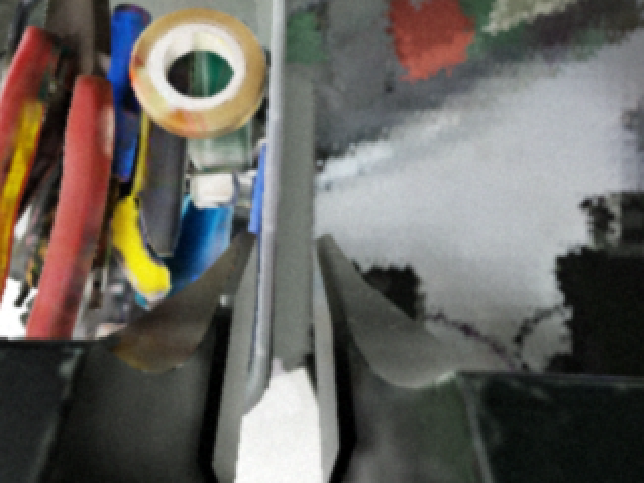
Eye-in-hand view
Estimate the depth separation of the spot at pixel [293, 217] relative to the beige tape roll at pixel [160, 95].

Roughly 46 mm

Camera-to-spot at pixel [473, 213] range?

Roughly 213 mm

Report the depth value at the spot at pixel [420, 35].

Roughly 221 mm

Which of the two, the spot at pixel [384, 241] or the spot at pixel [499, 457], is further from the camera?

The spot at pixel [384, 241]

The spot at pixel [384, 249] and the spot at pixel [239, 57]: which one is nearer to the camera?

The spot at pixel [239, 57]

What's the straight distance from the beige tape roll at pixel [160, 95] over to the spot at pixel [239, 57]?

Roughly 32 mm

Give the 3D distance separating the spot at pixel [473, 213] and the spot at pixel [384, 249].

Roughly 38 mm

